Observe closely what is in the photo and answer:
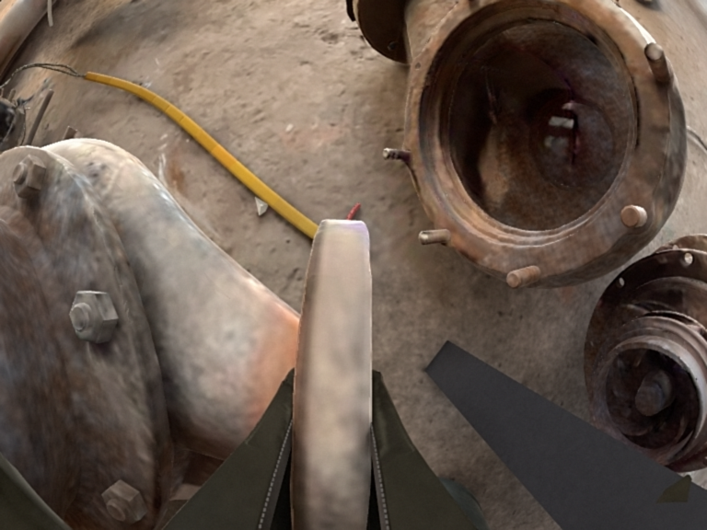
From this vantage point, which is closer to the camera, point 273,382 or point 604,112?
point 273,382

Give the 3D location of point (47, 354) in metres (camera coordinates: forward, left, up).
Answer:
(0.084, 0.121, -0.036)

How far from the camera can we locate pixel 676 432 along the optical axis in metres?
0.157

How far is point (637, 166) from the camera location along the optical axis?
0.124m

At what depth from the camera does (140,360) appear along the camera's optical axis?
0.332ft

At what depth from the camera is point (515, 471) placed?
0.134m

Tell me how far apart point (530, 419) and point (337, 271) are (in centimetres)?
15.1

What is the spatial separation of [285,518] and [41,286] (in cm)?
13.5

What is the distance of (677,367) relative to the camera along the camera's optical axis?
0.157 m

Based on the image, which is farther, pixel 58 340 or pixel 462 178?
pixel 462 178

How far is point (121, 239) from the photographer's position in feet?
0.393

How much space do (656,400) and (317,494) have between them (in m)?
0.286

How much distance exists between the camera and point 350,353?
0.079 m

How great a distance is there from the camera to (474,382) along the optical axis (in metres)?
0.241

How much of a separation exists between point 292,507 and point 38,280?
138 mm

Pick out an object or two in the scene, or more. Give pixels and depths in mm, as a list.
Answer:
- yellow cable (286,208): 351 mm
- rusty pump casing (586,142): 261 mm

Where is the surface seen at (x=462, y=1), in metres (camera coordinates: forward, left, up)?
(0.196, -0.091, 0.220)

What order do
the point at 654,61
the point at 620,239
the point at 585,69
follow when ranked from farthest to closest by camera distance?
1. the point at 585,69
2. the point at 620,239
3. the point at 654,61
